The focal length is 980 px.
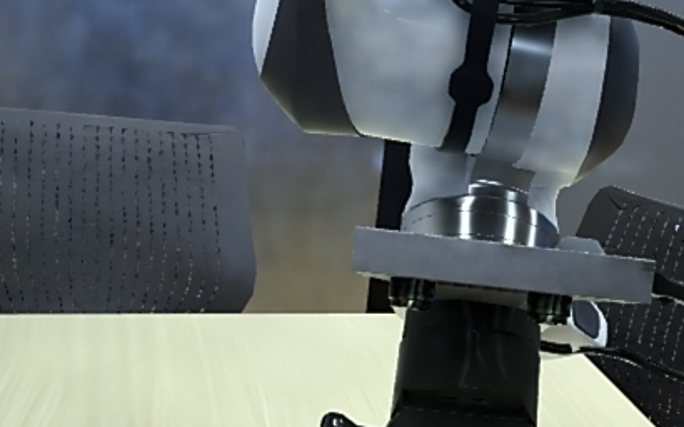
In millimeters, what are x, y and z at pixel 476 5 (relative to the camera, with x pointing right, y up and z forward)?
(58, 88, 426)

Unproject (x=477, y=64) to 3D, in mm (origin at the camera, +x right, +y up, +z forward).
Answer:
(60, 64, 432)

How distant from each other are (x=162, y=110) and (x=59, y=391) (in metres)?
1.226

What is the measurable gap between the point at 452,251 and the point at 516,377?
0.086 m

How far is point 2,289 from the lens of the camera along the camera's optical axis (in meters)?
1.423

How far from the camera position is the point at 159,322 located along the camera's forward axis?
1.119 m

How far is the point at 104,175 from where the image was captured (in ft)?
4.688

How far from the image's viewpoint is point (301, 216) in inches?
88.21

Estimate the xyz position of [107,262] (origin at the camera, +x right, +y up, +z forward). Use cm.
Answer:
(-32.3, -7.4, 144.9)

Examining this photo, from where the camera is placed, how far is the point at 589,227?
1.379m

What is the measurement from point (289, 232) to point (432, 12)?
1823 millimetres

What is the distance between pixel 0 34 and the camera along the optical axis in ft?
6.656

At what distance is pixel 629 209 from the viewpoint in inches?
53.67

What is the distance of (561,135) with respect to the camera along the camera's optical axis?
0.449m

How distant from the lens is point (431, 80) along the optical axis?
17.31 inches
